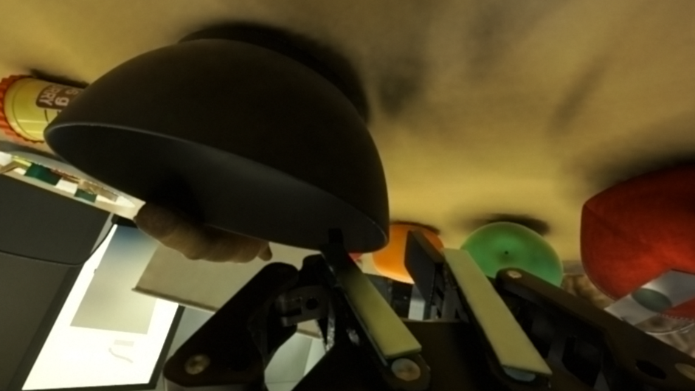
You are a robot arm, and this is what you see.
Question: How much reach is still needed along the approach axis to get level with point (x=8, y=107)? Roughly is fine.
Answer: 6 centimeters

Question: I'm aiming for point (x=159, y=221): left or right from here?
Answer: left

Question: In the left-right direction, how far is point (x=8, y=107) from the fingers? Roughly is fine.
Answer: left by 24 centimeters

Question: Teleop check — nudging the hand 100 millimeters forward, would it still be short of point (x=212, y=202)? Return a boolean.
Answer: false

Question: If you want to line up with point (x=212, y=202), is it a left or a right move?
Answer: left

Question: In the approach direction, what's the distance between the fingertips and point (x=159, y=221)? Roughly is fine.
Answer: 3 centimeters

